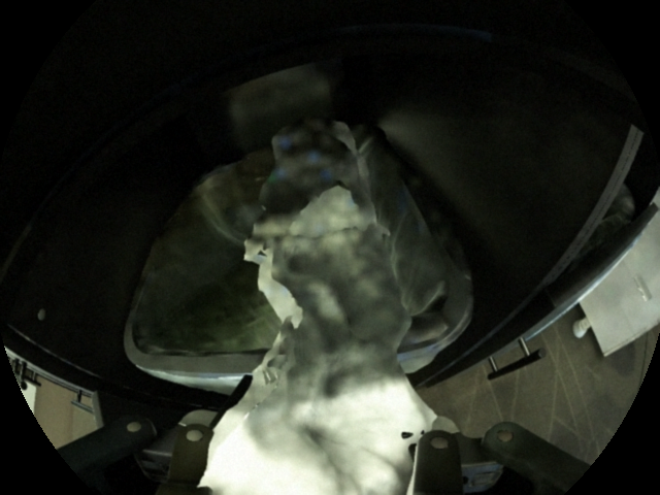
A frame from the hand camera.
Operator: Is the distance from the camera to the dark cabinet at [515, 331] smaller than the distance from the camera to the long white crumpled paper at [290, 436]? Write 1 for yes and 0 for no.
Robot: 0
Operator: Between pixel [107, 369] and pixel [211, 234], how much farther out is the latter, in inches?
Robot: 9.4
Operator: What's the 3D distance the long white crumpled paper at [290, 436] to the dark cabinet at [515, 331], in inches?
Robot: 9.2
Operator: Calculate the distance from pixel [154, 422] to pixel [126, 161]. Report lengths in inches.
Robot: 15.1
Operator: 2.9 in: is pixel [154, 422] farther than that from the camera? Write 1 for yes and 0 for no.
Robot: 1
